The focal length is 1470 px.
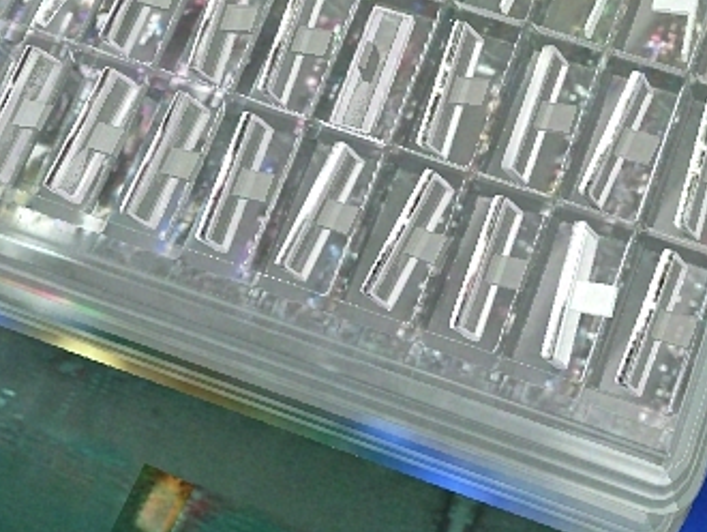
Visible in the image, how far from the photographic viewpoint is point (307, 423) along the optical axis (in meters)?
0.411

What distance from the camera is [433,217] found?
384mm

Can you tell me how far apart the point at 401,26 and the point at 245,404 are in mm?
114

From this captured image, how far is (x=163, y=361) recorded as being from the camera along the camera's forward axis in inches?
16.24

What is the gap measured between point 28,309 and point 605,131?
16.7cm

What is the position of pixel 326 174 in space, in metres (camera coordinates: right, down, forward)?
(-0.007, -0.023, 0.381)

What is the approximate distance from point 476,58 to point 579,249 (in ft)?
0.205

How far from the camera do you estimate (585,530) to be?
1.300 feet

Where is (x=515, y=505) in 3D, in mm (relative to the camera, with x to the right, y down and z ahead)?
(44, 64, 401)

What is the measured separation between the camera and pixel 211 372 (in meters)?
0.407

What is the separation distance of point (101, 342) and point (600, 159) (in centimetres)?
15.0

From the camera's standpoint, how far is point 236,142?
15.23 inches

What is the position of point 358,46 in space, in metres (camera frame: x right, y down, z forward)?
(0.001, -0.059, 0.398)

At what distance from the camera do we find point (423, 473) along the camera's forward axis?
16.03 inches

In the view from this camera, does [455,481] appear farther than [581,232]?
Yes

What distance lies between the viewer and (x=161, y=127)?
0.392 metres

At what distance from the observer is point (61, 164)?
1.288ft

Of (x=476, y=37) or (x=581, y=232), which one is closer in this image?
(x=581, y=232)

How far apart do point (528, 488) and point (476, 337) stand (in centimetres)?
4.4
